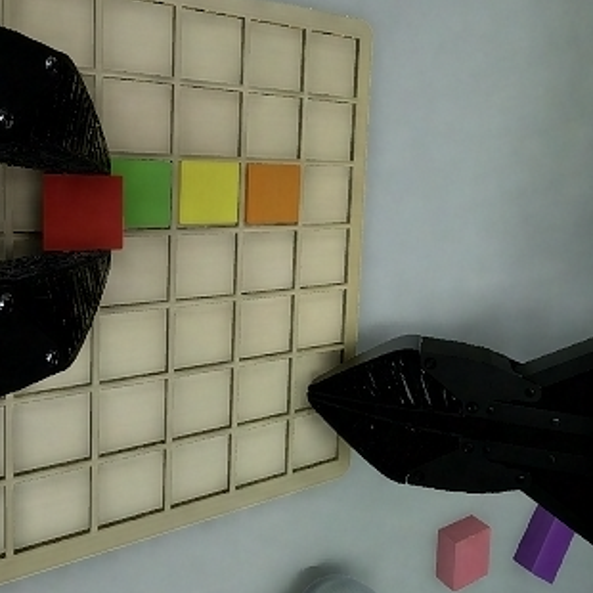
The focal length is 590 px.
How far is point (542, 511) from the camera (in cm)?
38.9
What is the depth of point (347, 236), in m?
0.280
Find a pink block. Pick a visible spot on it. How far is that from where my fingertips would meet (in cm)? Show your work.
Where the fingertips would meet: pixel (98, 212), depth ≈ 20.0 cm
Pink block: pixel (465, 565), depth ≈ 33.6 cm
Ahead = object depth - fingertip depth = 33.6 - 20.0 = 13.6 cm
Right of the fingertips ≈ 16.1 cm
Down from the fingertips ≈ 20.1 cm
Total distance = √(ahead² + right² + down²) = √(13.6² + 16.1² + 20.1²) = 29.1 cm
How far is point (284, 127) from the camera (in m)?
0.256
